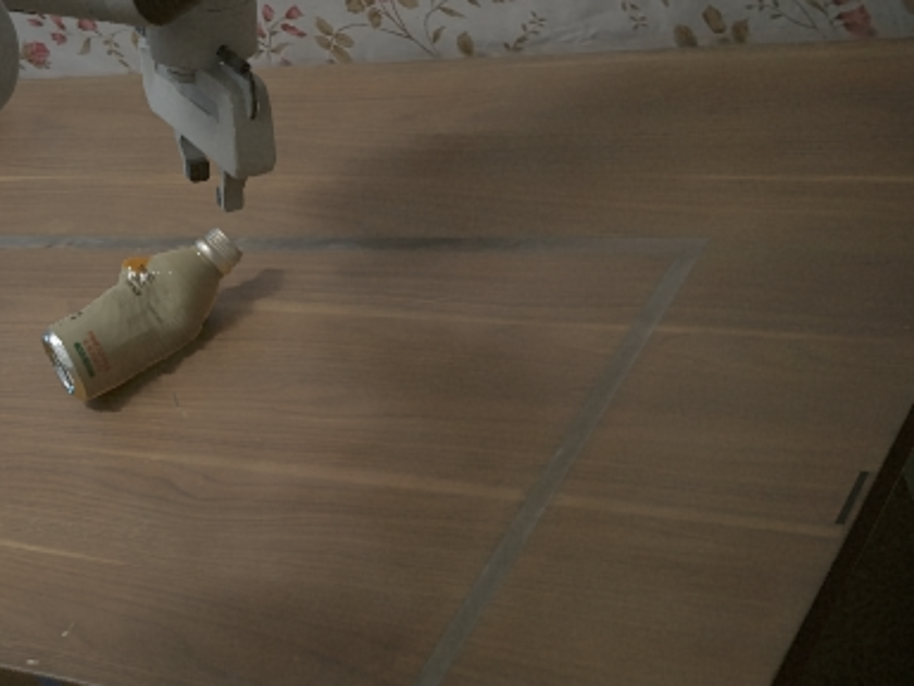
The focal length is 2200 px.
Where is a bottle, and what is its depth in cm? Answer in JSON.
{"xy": [141, 337], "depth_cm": 179.6}
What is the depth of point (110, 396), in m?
1.818
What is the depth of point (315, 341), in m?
1.753
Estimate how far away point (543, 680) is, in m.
1.359
